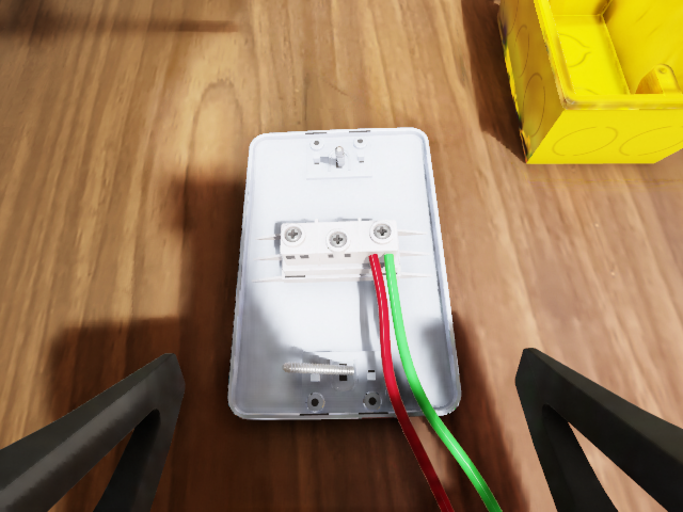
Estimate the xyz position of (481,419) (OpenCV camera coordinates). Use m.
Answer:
(0.050, 0.059, 0.132)

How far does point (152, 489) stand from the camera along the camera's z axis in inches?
3.67

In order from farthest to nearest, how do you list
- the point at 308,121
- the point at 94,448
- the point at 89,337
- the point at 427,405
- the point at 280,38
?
the point at 280,38 → the point at 308,121 → the point at 89,337 → the point at 427,405 → the point at 94,448

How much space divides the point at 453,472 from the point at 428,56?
0.639 ft

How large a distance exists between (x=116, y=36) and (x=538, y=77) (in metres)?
0.22

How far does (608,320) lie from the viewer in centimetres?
14.4

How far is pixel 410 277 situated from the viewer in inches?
5.86

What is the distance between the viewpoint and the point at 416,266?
0.15m

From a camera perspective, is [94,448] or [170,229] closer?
[94,448]

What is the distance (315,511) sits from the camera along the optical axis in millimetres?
123

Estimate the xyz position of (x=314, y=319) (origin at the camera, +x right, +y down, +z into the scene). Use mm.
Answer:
(-11, 25, 144)

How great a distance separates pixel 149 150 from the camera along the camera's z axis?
0.18 m

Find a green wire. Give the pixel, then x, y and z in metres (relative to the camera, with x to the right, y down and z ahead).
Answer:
(470, 466), at (0.038, 0.062, 0.109)

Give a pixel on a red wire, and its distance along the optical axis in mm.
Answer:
(415, 442), 110 mm

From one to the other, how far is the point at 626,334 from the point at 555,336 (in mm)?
27

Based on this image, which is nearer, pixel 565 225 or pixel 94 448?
pixel 94 448

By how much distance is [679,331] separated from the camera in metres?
0.14

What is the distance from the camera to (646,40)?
175 millimetres

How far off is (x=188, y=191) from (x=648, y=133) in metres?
0.19
